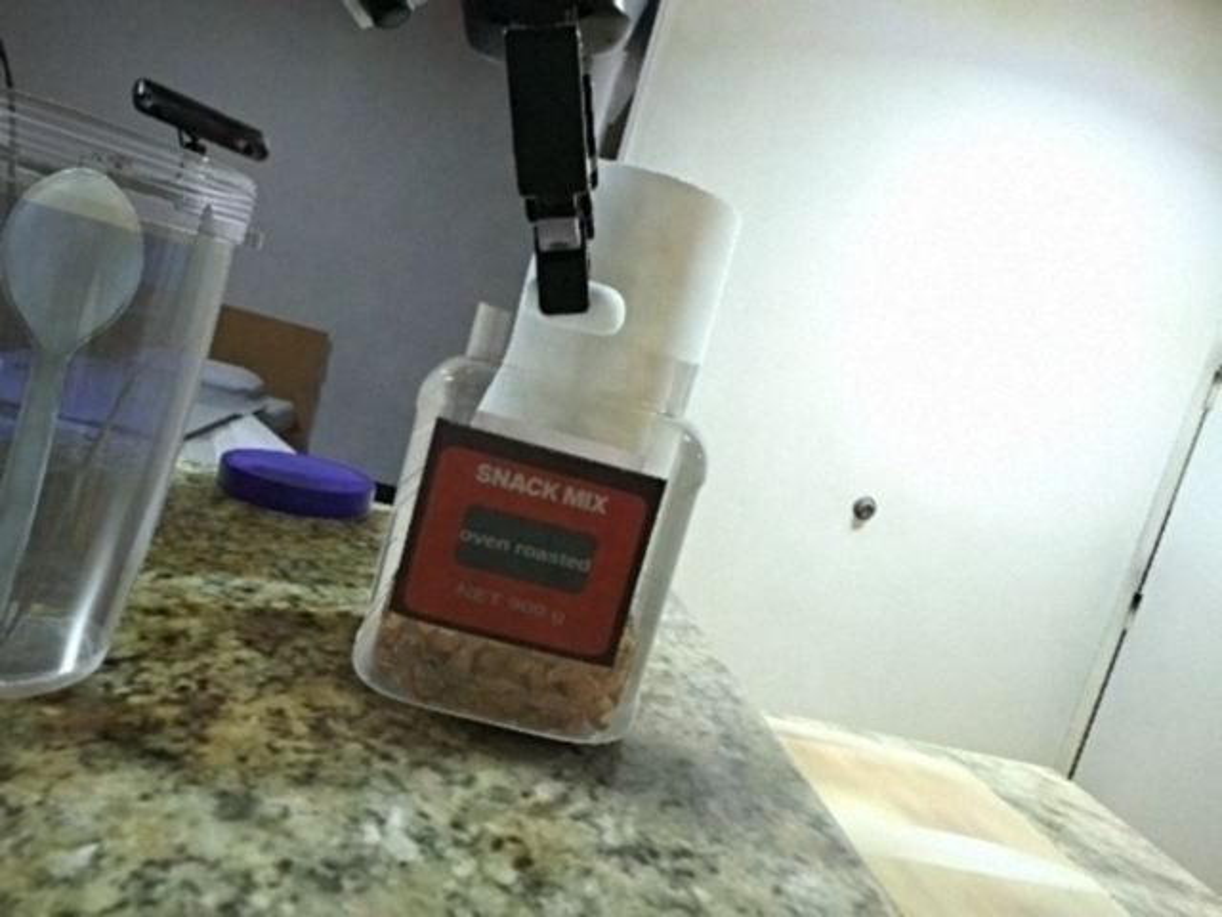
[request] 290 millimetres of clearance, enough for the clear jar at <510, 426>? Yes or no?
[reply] Yes
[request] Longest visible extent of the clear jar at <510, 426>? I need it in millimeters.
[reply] 166 millimetres
